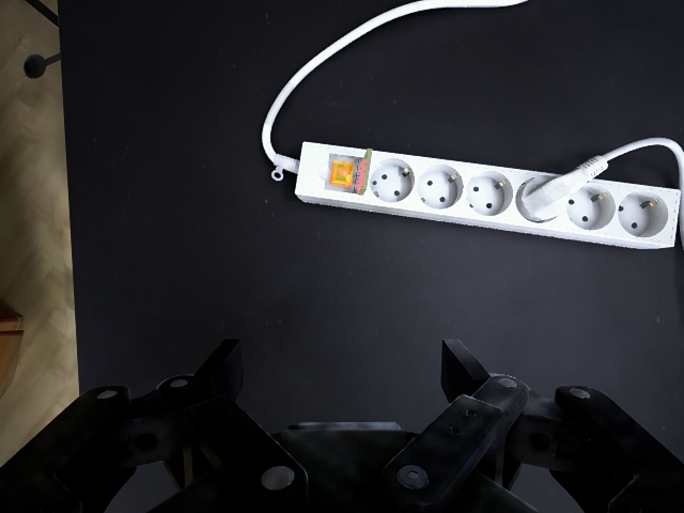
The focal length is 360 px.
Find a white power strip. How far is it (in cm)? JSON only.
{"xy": [323, 180], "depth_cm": 31.9}
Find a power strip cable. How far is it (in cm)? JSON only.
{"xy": [449, 3], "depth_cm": 34.8}
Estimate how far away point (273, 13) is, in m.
0.370
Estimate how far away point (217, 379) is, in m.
0.124
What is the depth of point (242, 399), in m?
0.357
